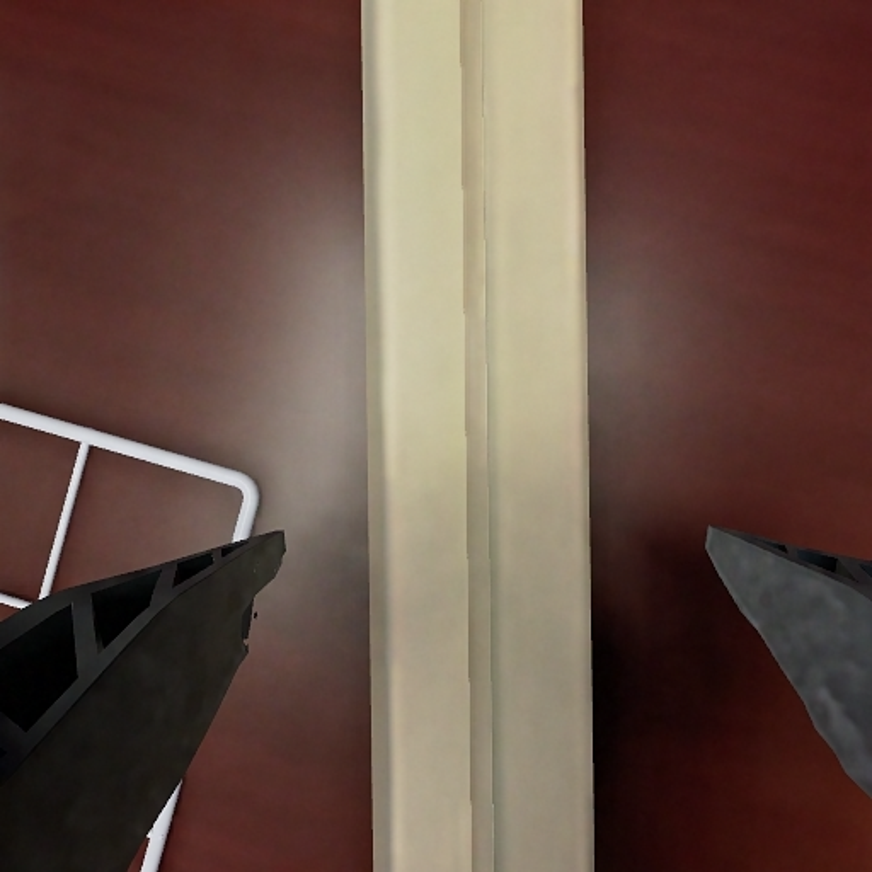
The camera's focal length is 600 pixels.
Tell me the distance from the viewpoint to the white wire grid panel at <249, 513>.
The camera is separated from the white wire grid panel at <249, 513> by 16 cm.
Do we move right or left to line up with the white wire grid panel at <249, 513>?
The white wire grid panel at <249, 513> is positioned to the gripper's left.
How much does the wrist need to advance for the fingertips to be even with the light wooden stand at <484, 188>?
For the fingertips to be even with the light wooden stand at <484, 188>, the arm must advance 5 cm.
The gripper must shift which way to line up with point <828, 150>, left or right?
With the gripper as reference, point <828, 150> sits to the right.
Quick one: gripper-relative move to point <683, 50>, all three components?
To land the fingertips on point <683, 50>, translate the gripper 5 cm to the right, 10 cm up and 9 cm forward.
How far off is point <750, 172> from the hand's fingertips?
Distance from the claw tips to point <750, 172> is estimated at 13 cm.
gripper cam: up or down to line up with the light wooden stand at <484, 188>?
For the jaws to point directly at the light wooden stand at <484, 188>, the camera frame direction is up.
